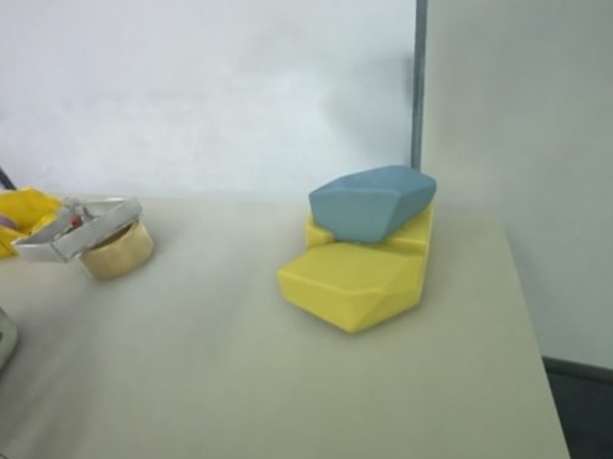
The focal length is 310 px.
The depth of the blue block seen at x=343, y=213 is 30 centimetres.
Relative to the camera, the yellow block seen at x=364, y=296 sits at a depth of 27 centimetres.
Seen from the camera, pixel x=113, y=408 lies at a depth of 28 centimetres.
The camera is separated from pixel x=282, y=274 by 29 centimetres.
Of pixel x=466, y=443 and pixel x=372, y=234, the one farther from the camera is pixel x=372, y=234.
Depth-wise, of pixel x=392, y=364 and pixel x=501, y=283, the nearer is pixel x=392, y=364.
